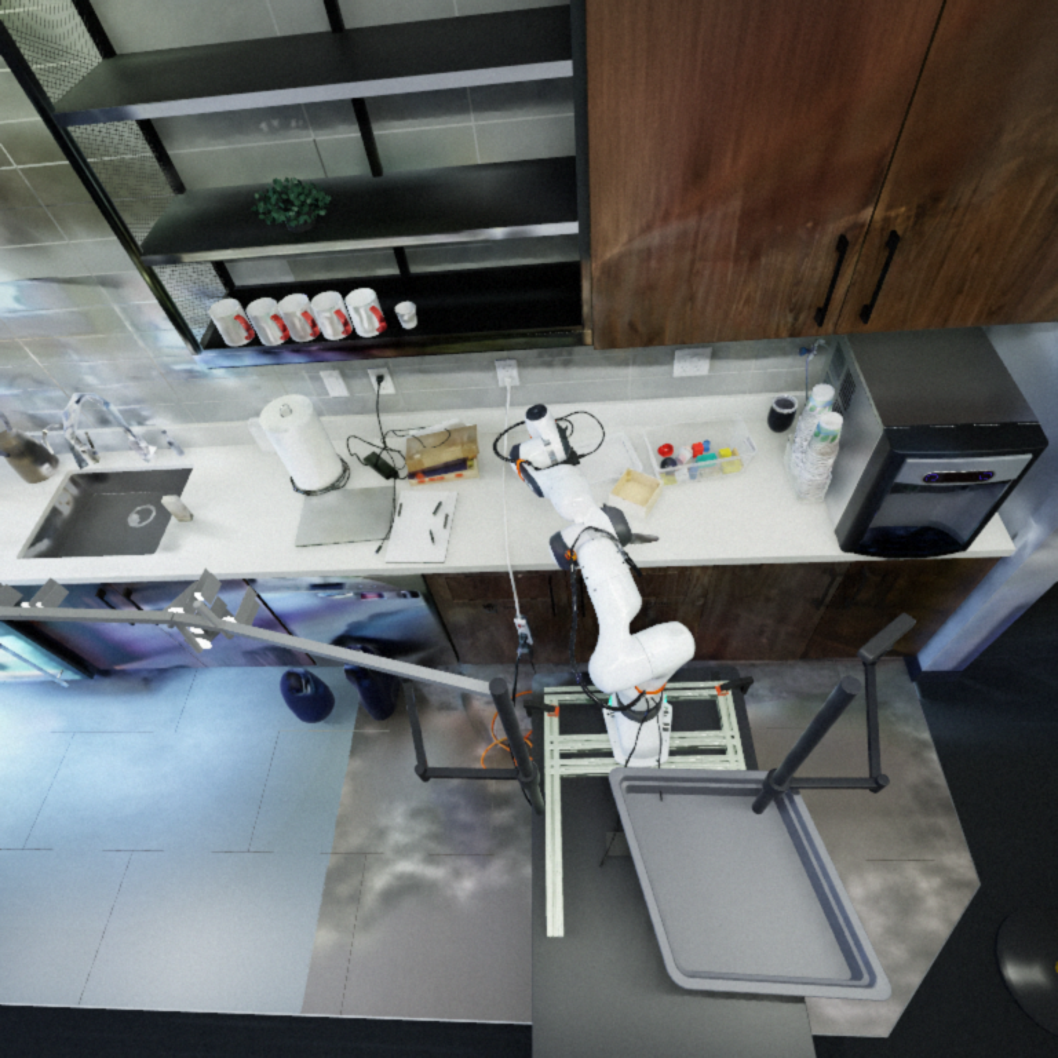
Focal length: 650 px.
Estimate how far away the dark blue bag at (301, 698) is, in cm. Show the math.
Actual size ≈ 15.8 cm
Edge pixels: (290, 710), (320, 680)
Size in the image = √((320 − 290)² + (710 − 680)²) = 42 px
Distance = focal length × actual size ÷ size in the image = 650 × 15.8 ÷ 42 = 244.5 cm
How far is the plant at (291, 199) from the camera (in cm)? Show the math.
Actual size ≈ 9.8 cm
Edge pixels: (285, 223), (297, 179)
Size in the image = √((297 − 285)² + (223 − 179)²) = 46 px
Distance = focal length × actual size ÷ size in the image = 650 × 9.8 ÷ 46 = 138.5 cm
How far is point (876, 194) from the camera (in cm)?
135.3
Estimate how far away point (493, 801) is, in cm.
245.2
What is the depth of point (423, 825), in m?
2.42
